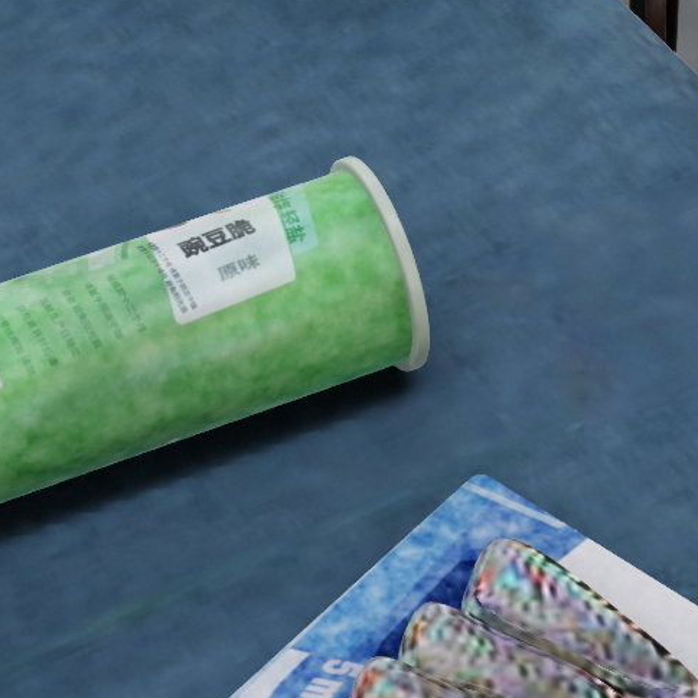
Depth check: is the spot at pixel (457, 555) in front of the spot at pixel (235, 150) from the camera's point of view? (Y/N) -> Y.
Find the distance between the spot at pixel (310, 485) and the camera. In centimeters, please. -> ~82.2 centimetres.
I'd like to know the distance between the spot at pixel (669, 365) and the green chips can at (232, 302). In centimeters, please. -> ~14.9 centimetres.
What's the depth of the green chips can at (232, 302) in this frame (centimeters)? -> ~79.5 centimetres.
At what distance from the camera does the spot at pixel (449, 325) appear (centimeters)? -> ~86.5 centimetres.
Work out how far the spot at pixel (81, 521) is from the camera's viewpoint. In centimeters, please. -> ~81.8 centimetres.
